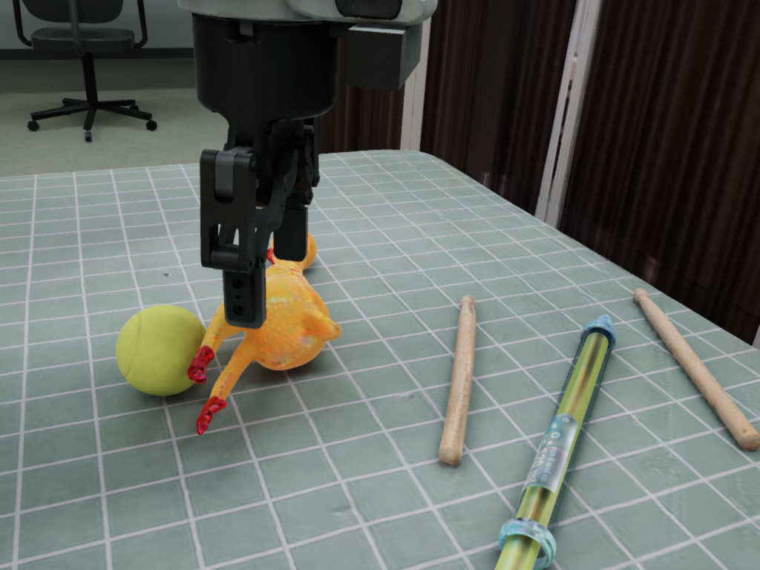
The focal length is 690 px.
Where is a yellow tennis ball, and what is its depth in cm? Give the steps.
Location: (153, 332)
Opposite edges: (149, 394), (168, 305)
Apparent span = √((168 - 149)² + (394 - 305)²) = 91 px
Actual span ≈ 6.5 cm
Distance = focal length × actual span / apparent span = 690 × 6.5 / 91 = 49.3 cm
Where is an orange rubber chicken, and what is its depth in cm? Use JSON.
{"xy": [306, 317], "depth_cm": 53.0}
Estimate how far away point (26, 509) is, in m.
0.413
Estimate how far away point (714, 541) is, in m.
0.423
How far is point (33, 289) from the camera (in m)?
0.651
